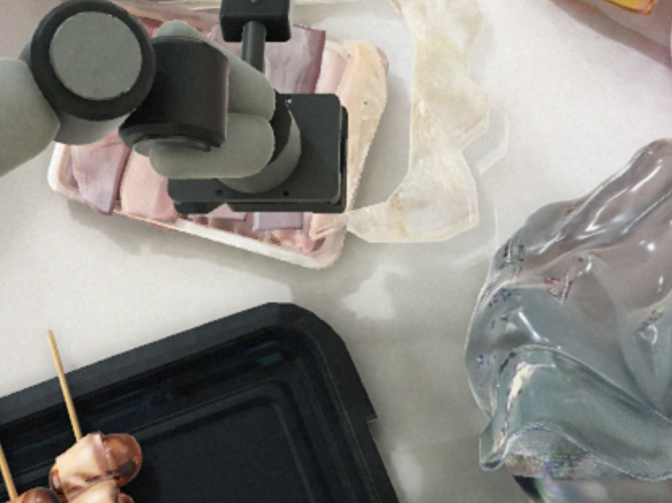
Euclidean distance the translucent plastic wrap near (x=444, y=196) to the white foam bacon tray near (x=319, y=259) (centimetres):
9
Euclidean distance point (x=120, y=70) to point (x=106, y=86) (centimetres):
1
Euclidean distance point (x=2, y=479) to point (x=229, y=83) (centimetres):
34
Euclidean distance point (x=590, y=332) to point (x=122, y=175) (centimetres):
37
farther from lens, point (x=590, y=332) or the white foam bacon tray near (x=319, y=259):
white foam bacon tray near (x=319, y=259)
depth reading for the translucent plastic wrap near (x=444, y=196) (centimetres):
111
